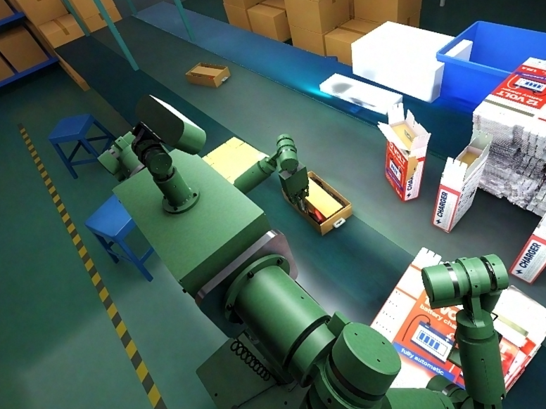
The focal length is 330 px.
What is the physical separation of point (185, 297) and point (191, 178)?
5.471 feet

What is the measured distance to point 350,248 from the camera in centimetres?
123.0

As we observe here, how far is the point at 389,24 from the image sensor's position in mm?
1855

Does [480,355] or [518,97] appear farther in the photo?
[518,97]

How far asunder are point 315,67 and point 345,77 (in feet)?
1.03

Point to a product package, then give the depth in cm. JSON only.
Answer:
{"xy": [395, 154], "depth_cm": 121.8}

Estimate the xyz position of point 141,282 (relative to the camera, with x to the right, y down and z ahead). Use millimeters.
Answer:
(-868, 507, 2324)

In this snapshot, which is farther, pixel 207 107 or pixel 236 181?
pixel 207 107

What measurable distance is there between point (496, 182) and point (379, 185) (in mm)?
431

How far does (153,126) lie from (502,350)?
3.005ft

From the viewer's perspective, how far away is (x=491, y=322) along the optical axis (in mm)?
514

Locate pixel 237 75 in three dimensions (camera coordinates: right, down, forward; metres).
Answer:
(-0.241, -0.890, 2.245)

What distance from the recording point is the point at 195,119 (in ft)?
6.59

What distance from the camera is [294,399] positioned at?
4.537 feet

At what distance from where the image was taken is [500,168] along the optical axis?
1129mm

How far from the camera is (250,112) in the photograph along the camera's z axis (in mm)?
1934

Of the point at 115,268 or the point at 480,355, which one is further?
the point at 115,268

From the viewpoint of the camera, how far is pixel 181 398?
5.946 feet
